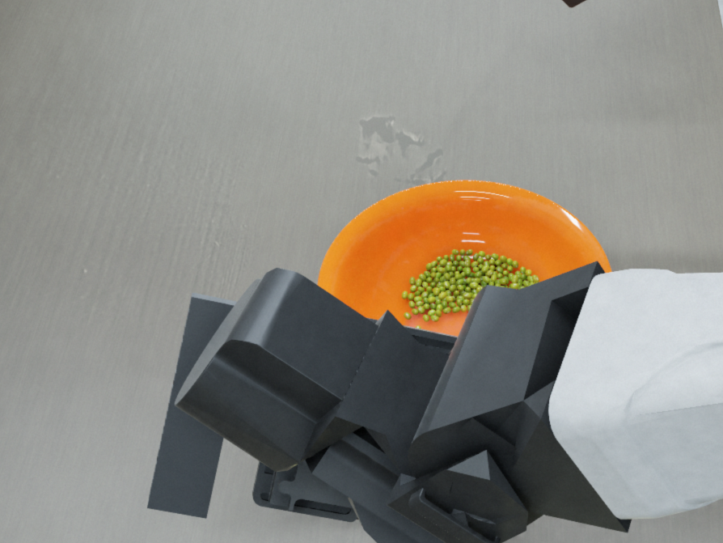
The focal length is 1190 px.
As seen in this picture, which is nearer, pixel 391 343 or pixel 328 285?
pixel 391 343

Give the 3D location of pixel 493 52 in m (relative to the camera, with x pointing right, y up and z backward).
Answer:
(0.104, 0.172, -0.937)

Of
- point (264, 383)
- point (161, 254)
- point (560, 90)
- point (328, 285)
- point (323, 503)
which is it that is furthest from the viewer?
point (560, 90)

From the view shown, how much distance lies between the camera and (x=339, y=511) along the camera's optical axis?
0.561 metres

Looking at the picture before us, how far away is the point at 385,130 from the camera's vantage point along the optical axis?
884 millimetres

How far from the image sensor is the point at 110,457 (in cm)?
70.7

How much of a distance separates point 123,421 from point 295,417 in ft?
1.057

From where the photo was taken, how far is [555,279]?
399mm

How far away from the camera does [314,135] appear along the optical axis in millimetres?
885

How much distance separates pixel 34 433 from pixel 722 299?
493 mm

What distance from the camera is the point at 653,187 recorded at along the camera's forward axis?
2.712ft

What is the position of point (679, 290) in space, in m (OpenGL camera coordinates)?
(0.095, -0.006, -0.355)

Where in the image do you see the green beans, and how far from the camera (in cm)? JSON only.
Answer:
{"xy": [499, 269], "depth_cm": 75.9}

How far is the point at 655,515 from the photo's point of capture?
0.364 metres

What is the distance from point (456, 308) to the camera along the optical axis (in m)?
0.745

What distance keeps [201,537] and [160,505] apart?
0.176 metres

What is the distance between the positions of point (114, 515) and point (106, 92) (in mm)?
382

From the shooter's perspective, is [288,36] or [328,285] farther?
[288,36]
